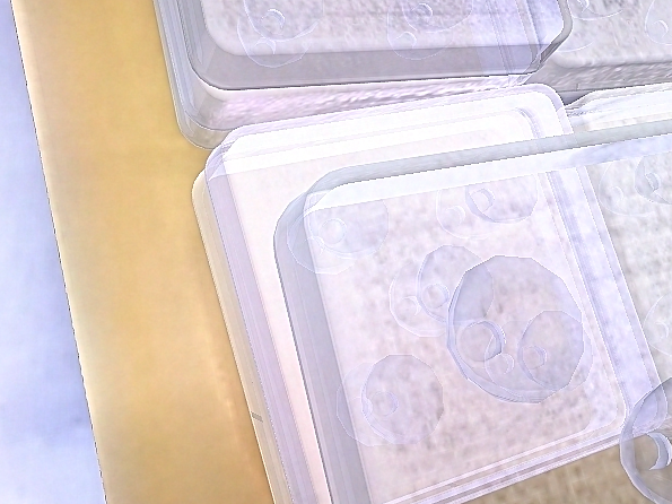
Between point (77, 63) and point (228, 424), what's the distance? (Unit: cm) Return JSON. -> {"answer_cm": 10.5}
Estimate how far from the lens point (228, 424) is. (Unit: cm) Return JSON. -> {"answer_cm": 21.8}
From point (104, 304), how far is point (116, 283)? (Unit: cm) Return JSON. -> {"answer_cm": 0.6}
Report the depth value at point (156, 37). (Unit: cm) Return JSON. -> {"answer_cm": 23.9}
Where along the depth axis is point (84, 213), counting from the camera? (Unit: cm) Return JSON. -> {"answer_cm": 22.0}
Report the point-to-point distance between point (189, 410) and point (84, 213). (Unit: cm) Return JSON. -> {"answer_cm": 5.8}
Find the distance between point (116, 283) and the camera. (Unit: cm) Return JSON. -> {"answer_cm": 21.8}
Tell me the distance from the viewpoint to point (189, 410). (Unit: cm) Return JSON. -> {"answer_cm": 21.5}
